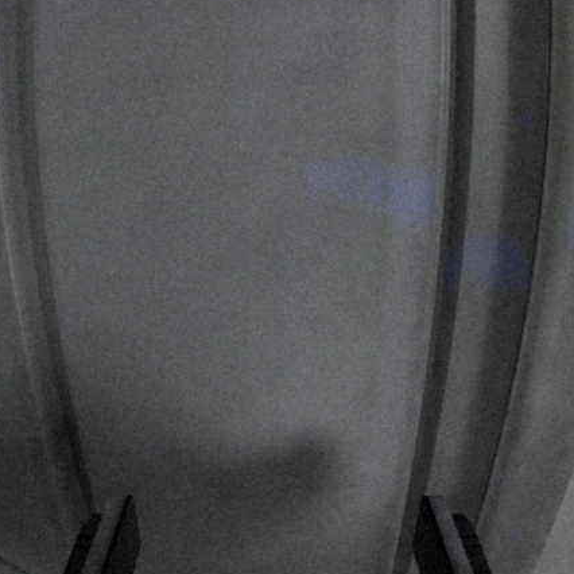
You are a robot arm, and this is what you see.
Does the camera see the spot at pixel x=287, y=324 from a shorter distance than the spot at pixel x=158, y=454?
yes
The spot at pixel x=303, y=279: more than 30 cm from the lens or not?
no
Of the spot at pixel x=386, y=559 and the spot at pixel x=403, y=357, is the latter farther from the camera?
no
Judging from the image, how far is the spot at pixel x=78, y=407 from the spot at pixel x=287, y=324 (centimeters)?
13.5 cm
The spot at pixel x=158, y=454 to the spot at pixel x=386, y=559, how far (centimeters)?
12.1 cm
